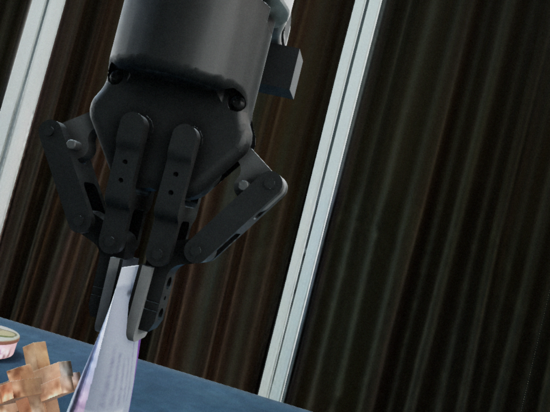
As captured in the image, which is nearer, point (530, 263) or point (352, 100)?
point (530, 263)

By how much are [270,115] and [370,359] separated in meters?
0.437

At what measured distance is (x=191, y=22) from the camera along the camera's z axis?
0.262 m

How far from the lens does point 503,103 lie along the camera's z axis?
901 millimetres

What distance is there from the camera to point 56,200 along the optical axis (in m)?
1.012

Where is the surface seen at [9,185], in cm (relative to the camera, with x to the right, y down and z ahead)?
(-45.3, -3.5, 100.7)

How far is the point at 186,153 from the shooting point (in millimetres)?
276

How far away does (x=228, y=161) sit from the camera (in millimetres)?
284

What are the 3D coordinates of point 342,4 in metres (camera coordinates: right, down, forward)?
(0.117, -0.351, 1.024)

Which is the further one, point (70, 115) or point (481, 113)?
point (70, 115)

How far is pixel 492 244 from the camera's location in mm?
878

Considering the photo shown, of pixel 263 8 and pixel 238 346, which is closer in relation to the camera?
pixel 263 8

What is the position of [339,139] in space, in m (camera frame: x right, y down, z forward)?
(0.108, -0.112, 0.990)

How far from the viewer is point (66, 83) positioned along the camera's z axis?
102.3 cm

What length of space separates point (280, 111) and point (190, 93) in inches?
29.13

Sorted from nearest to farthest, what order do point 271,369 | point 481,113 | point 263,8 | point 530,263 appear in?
point 263,8 → point 530,263 → point 481,113 → point 271,369

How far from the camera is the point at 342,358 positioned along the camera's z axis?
0.944m

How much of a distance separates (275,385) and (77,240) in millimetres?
416

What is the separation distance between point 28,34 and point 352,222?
639mm

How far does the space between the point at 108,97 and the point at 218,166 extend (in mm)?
65

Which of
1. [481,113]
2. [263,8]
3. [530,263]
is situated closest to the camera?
[263,8]

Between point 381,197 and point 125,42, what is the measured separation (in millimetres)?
728

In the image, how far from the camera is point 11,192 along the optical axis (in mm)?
1009
